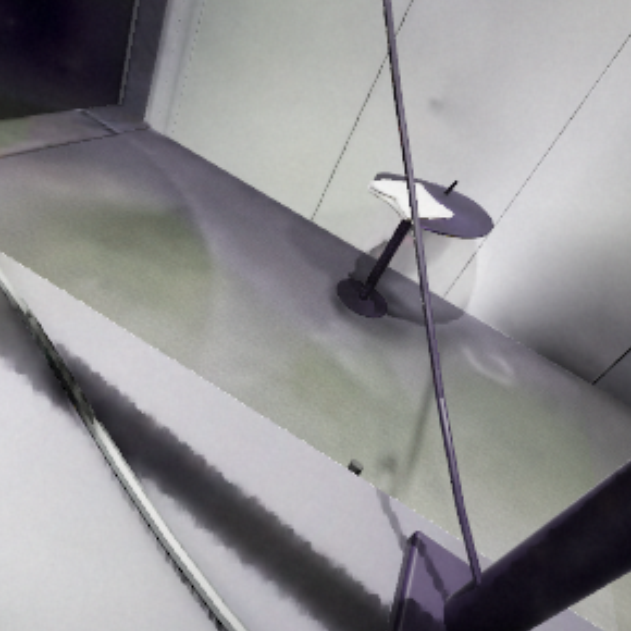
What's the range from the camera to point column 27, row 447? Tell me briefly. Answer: 20cm or so.
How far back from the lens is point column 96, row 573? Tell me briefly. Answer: 18cm.
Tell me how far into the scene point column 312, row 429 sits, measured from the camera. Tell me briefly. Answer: Depth: 131cm.
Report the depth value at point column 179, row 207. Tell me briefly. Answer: Roughly 184cm.
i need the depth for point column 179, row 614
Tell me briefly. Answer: Roughly 19cm from the viewpoint.
